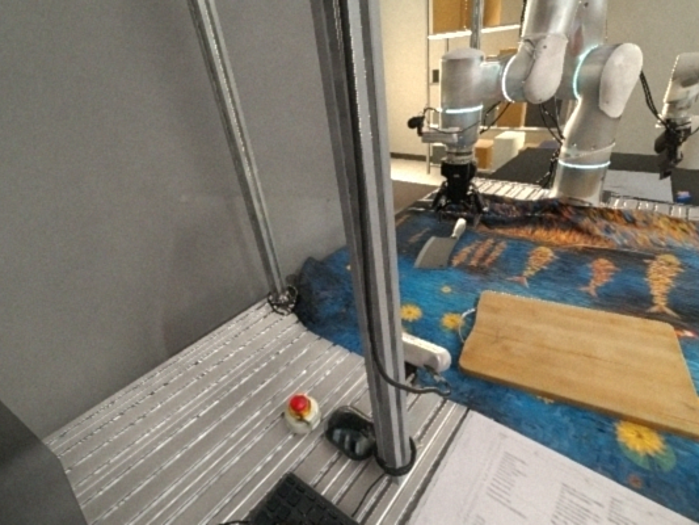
Query: Could you work out the distance between the wooden cutting board at (589, 352) and the computer mouse at (348, 419)? Use centimetres.
Result: 42.0 cm.
Query: Is the emergency stop button at (306, 416) nearer the camera than the knife at (442, 246) is? Return a boolean.
Result: True
Query: depth check: point (138, 395) vs the wooden cutting board at (589, 352), which is farther
Result: Point (138, 395).
